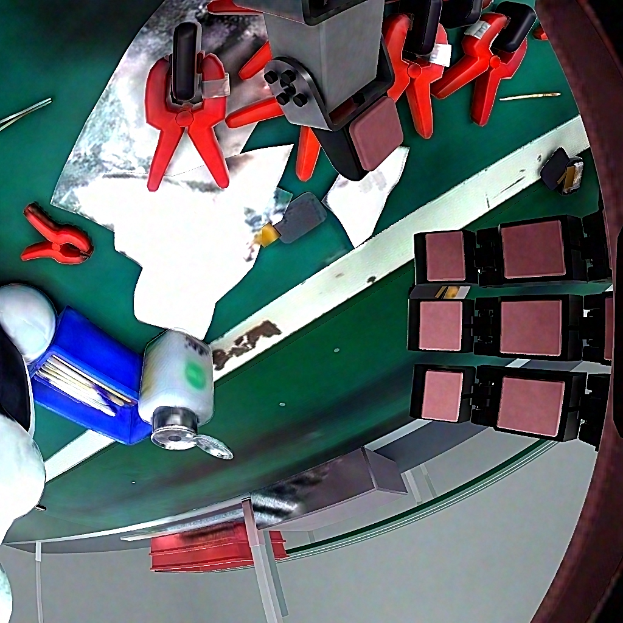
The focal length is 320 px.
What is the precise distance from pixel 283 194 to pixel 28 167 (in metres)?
0.18

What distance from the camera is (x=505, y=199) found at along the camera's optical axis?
9.70 inches

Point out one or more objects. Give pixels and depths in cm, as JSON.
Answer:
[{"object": "large white sheet", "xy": [185, 283], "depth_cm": 22.8}, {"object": "white bottle", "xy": [182, 380], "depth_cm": 22.1}, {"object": "red clamp", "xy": [486, 33], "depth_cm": 12.4}]

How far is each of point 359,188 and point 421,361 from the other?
0.26 metres

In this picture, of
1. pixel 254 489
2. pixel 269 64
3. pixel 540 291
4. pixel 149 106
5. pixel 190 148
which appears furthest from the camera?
pixel 254 489

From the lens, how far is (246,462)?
48.8 cm

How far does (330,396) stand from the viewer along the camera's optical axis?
1.292 ft

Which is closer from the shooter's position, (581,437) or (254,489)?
(581,437)

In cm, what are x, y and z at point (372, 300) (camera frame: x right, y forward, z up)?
(5.6, 29.3, 1.0)

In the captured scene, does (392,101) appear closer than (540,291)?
Yes

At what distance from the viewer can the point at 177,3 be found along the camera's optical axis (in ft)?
0.34

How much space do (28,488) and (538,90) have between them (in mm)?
444

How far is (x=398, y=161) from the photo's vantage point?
0.649 ft

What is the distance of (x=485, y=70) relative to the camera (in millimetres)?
146

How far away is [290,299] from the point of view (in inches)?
10.62

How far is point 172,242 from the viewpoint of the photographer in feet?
0.66

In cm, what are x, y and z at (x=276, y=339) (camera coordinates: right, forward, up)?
(-3.3, 29.9, -2.6)

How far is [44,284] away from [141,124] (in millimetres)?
150
